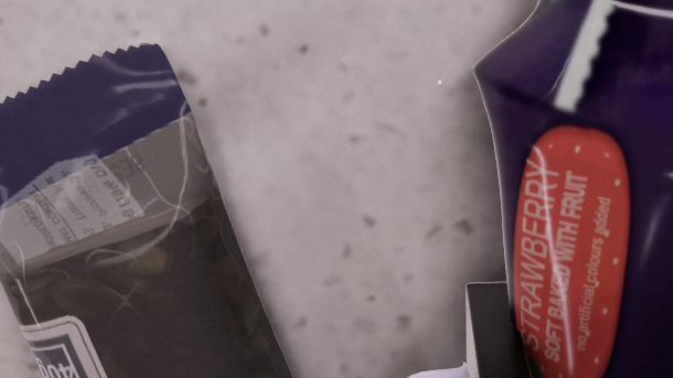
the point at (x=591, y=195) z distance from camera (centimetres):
13.2
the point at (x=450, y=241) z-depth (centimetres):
16.5
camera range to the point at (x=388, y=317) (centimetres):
17.0
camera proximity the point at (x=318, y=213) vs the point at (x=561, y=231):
point at (x=561, y=231)
